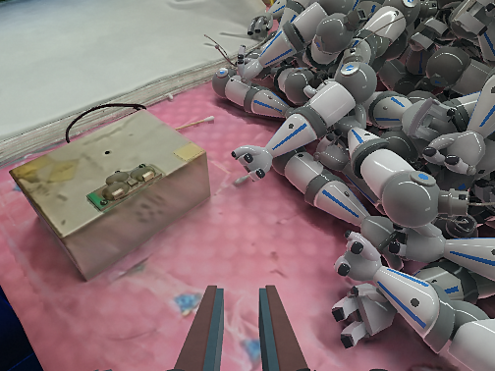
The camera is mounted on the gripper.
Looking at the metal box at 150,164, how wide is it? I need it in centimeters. 12.4
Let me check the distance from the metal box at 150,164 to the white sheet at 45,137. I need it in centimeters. 17.9
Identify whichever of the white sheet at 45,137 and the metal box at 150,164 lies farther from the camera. white sheet
